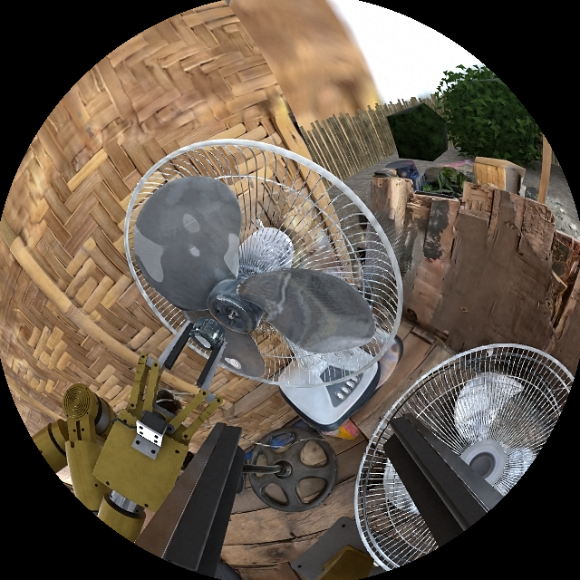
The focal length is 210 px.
Question: How far in the gripper's pointing direction does the grey fan blade near column 200, row 219 lie beyond the fingertips?
Answer: 15.2 cm

Question: I want to know how far the dark grey blade cap is from the camera.
Answer: 24.3 cm

Question: What's the sideways correction so the jaws line up with the dark grey blade cap?
Answer: 10.9 cm to the left

